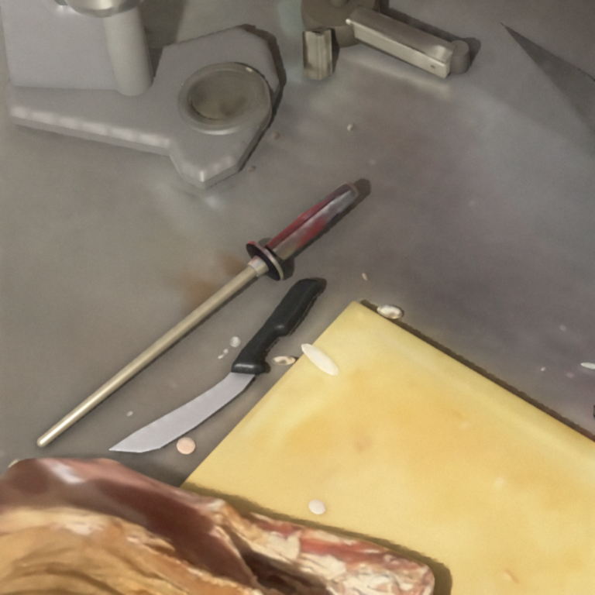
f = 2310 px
distance the grey clipping press @ 61,48 to the black handled curved knife @ 281,321 ... 0.4 m
the grey clipping press @ 61,48 depth from viewpoint ... 2.5 m
sensor-to-small metal hardware @ 359,22 distance ... 2.5 m
measured depth of the black handled curved knife @ 281,321 ... 2.3 m
distance between the honing steel @ 300,236 and the small metal hardware @ 359,22 ... 0.3 m
